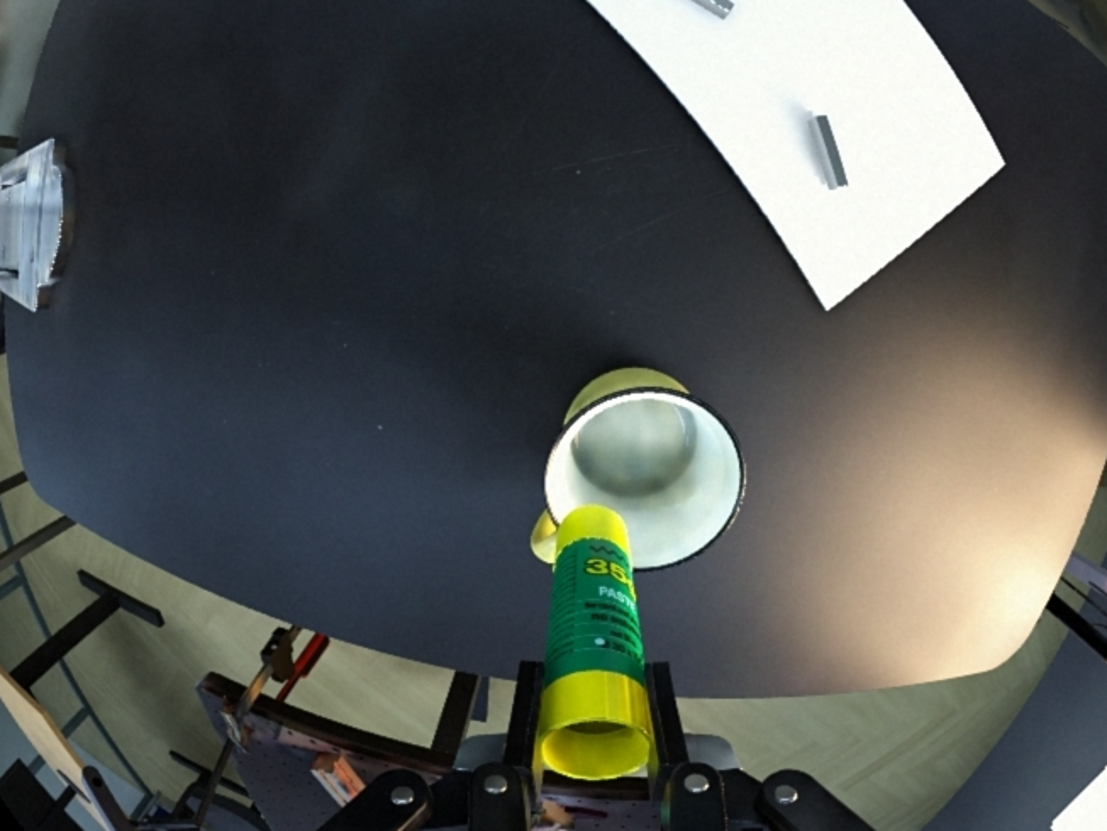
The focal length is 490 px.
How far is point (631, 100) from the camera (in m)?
0.263
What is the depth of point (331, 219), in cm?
27.9
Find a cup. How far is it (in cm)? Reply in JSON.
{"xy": [690, 467], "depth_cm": 29.6}
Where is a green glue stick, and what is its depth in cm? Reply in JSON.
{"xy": [595, 592], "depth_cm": 14.6}
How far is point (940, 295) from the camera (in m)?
0.287
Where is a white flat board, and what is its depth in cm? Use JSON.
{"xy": [731, 50], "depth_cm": 24.9}
